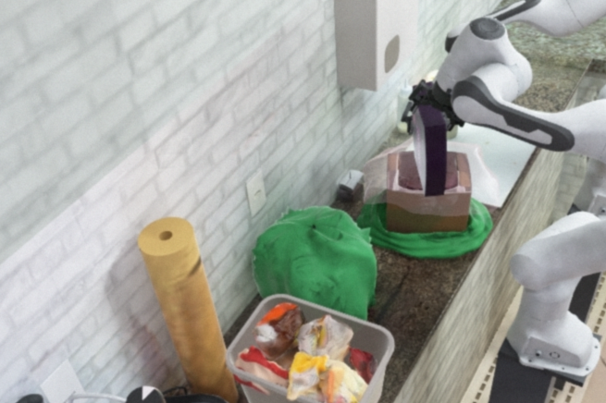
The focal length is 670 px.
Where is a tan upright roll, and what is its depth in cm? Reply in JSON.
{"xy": [191, 307], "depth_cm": 148.6}
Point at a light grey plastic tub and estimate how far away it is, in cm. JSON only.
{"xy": [365, 338], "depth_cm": 169.5}
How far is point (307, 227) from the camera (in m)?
1.85
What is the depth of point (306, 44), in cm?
184.4
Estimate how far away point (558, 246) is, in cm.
146.9
